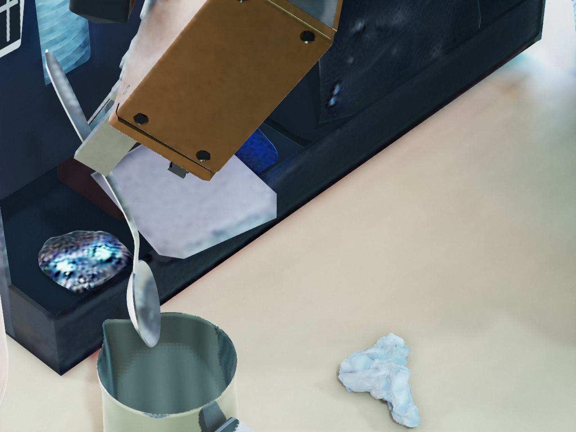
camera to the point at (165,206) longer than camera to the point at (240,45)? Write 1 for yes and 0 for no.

1

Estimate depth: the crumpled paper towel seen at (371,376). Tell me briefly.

0.959 m.

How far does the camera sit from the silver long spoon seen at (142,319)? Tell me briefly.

0.839 m, roughly.

